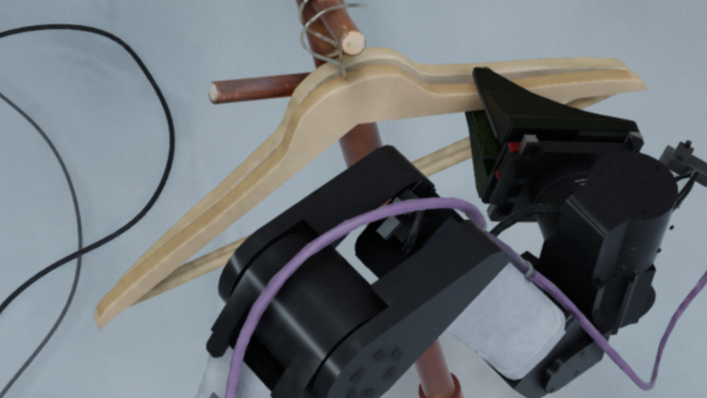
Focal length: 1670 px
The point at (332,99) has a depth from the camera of 1.14m.
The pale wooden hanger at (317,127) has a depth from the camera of 1.15m.
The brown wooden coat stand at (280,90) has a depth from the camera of 1.19m.
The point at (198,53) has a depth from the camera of 2.24m.
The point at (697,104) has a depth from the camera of 2.08m.
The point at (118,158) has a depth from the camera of 2.18m.
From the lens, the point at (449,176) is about 2.09m away.
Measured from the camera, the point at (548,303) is 1.01m away.
